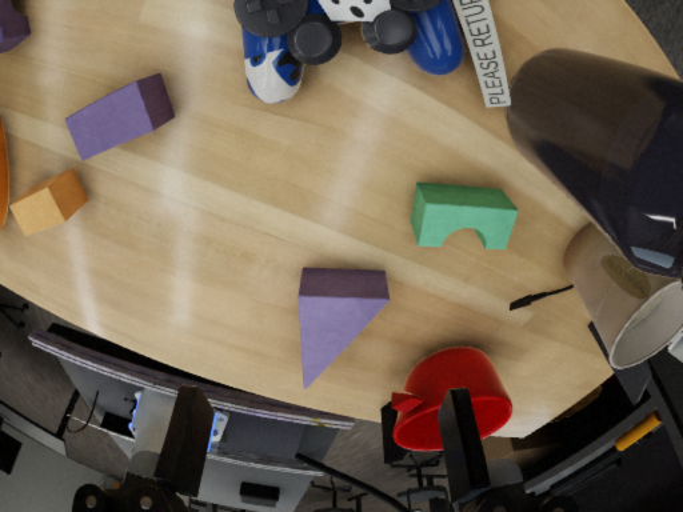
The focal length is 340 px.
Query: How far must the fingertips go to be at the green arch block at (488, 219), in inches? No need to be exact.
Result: Roughly 7 inches.
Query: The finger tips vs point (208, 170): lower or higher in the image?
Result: Lower.
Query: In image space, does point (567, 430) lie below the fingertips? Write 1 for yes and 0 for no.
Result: 1.
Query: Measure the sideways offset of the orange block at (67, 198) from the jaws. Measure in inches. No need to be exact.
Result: Left by 9 inches.
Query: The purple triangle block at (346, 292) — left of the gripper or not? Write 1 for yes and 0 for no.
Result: 0
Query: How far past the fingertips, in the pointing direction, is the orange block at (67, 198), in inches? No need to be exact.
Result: Roughly 6 inches.
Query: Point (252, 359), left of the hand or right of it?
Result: Left.
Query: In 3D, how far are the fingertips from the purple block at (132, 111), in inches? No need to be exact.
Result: Roughly 8 inches.
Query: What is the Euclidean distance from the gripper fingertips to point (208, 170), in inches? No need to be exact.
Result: Roughly 8 inches.
